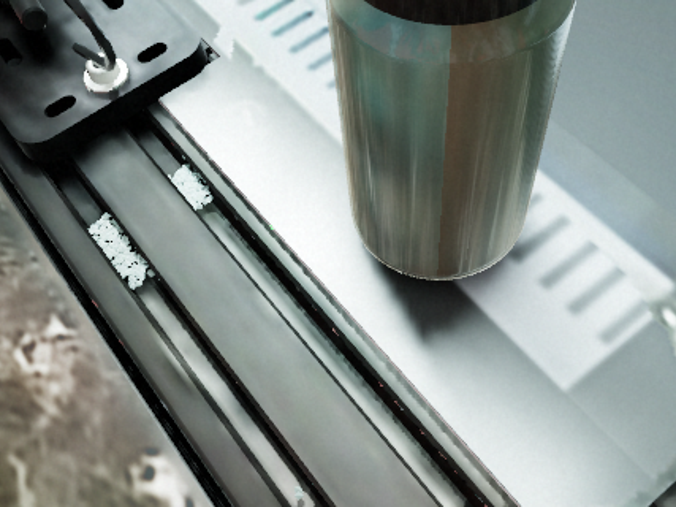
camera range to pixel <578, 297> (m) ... 0.21
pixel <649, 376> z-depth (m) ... 0.19
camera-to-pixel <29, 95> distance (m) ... 0.25
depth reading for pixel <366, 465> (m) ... 0.19
